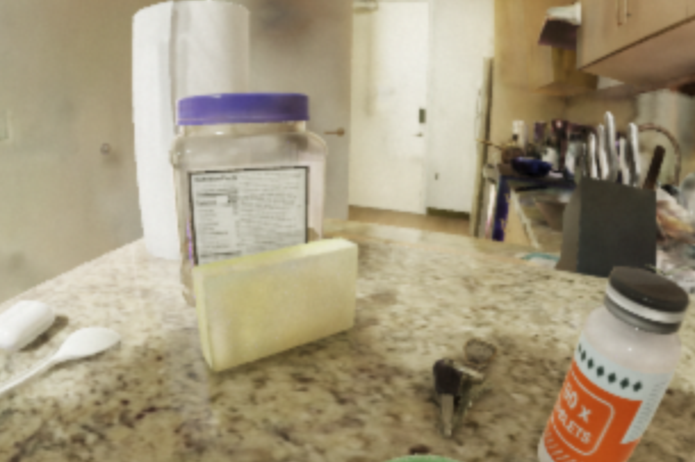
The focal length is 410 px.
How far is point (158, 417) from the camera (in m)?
0.211
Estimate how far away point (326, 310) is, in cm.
29.2
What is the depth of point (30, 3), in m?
1.086
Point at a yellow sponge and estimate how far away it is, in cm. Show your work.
Location: (301, 294)
Edge pixels: (270, 250), (289, 348)
Size in pixels = √((289 − 270)² + (348 − 250)²) = 100 px
Actual size ≈ 7.0 cm
Depth = focal length × actual size / size in pixels = 410 × 7.0 / 100 = 28.7 cm
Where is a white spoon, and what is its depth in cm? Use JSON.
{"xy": [105, 337], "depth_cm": 27.0}
